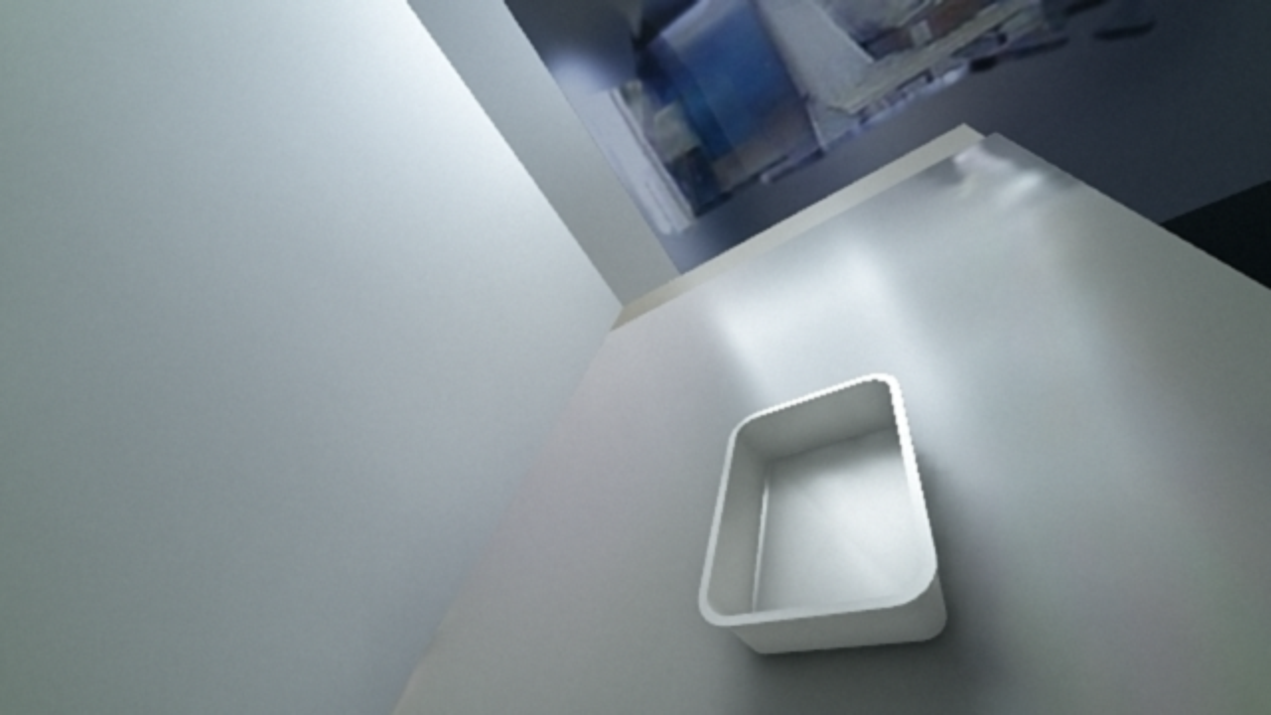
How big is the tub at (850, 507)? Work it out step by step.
Physical size ≈ 13.4 cm
Edges: (709, 539), (925, 503)
Size in the image = √((925 − 709)² + (539 − 503)²) = 219 px
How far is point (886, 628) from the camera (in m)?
0.27
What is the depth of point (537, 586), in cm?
51.3
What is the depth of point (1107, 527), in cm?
26.7
